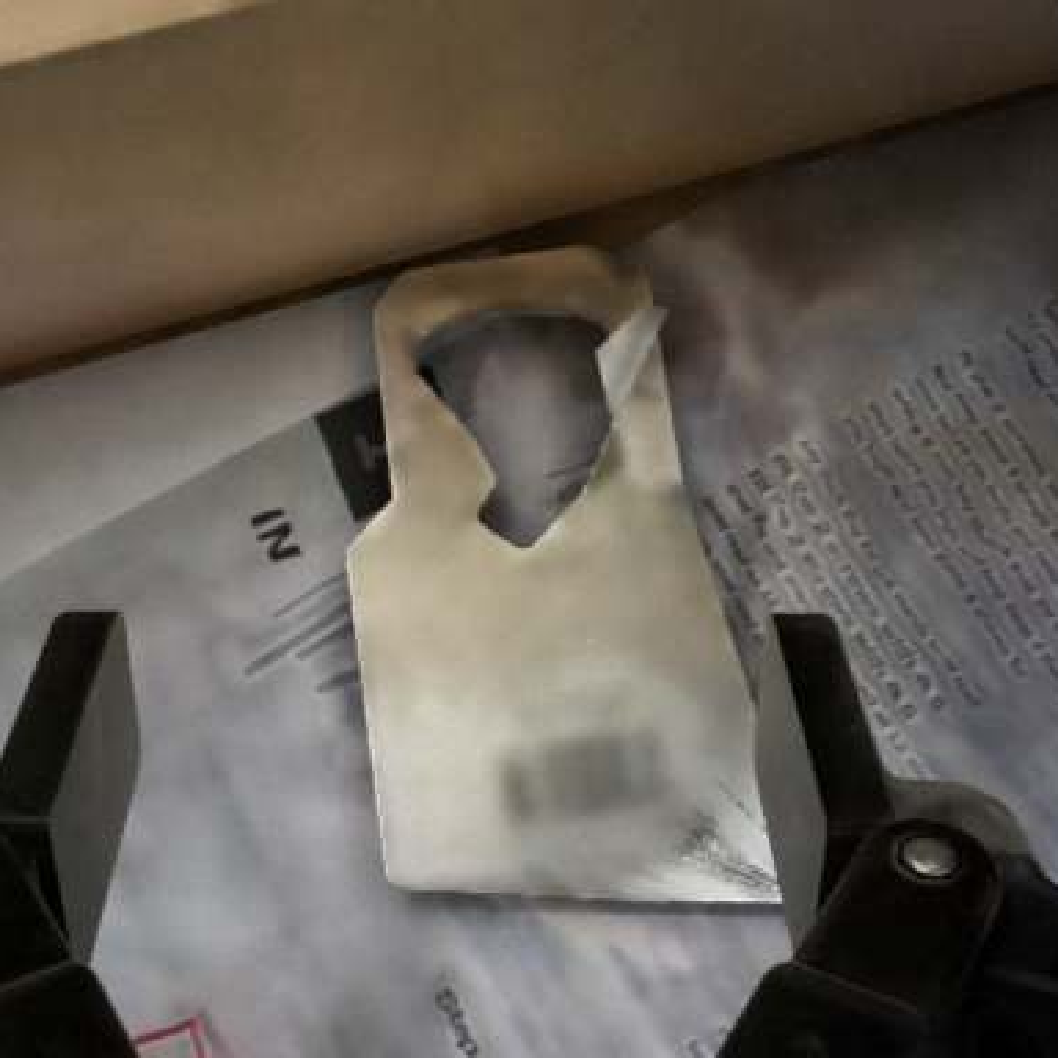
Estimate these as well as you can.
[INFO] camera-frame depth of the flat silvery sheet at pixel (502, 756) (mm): 241
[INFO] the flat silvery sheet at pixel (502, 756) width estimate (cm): 5
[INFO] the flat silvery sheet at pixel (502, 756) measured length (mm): 104
